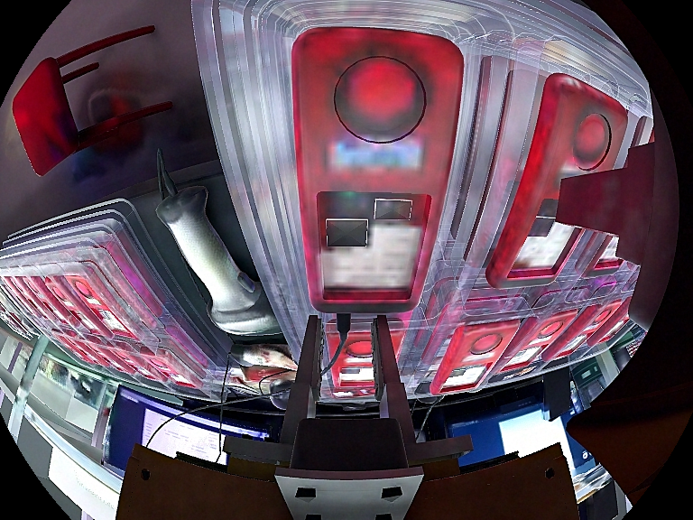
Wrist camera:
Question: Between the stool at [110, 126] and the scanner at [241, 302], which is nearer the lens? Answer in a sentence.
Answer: The scanner sits closer.

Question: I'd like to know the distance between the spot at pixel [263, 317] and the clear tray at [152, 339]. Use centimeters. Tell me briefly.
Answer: 12.7 centimetres or so.

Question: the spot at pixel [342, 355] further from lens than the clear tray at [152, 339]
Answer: no

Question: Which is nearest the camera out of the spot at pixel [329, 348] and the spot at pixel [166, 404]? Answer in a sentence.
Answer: Pretty sure it's the spot at pixel [329, 348].

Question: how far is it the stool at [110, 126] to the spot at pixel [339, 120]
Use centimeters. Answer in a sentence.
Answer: That's roughly 83.8 centimetres.

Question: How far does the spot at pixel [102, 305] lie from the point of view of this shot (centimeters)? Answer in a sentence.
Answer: It's 17.2 centimetres away.

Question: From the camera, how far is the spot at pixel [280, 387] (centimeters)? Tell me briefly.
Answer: About 38.7 centimetres.

